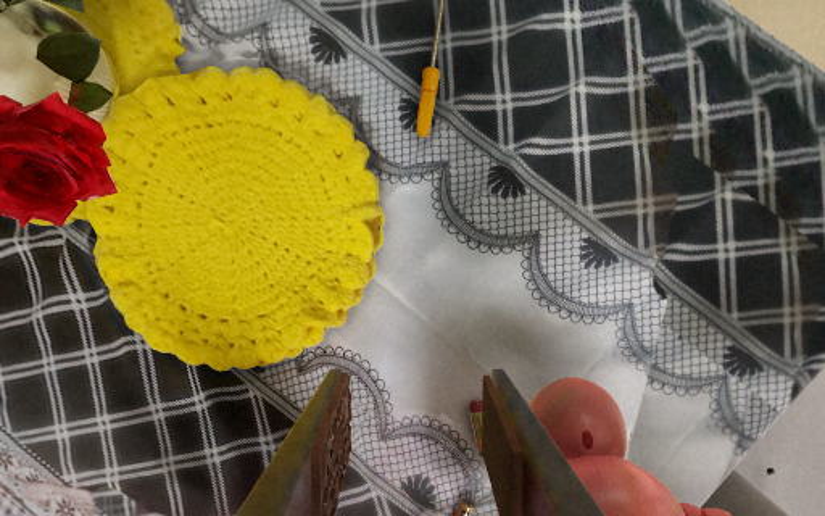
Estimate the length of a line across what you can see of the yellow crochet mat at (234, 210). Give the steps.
True size ≈ 27.9 cm
Edge pixels: (206, 66), (264, 365)
Apparent size = √((264 − 206)² + (365 − 66)²) = 305 px
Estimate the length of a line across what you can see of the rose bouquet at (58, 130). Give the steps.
True size ≈ 13.1 cm
Edge pixels: (58, 32), (58, 227)
Apparent size = 227 − 32 = 195 px
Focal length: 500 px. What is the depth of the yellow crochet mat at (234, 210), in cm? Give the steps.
Distance from the camera = focal length × true size / apparent size = 500 × 27.9 / 305 = 45.7 cm
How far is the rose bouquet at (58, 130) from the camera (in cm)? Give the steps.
Distance from the camera = focal length × true size / apparent size = 500 × 13.1 / 195 = 33.6 cm
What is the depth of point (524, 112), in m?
0.446
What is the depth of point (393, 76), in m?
0.457
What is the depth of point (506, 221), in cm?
45.1
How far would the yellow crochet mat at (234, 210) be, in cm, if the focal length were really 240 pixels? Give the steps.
Distance from the camera = focal length × true size / apparent size = 240 × 27.9 / 305 = 22.0 cm
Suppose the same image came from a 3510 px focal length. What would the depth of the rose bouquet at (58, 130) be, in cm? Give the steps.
Distance from the camera = focal length × true size / apparent size = 3510 × 13.1 / 195 = 235.8 cm
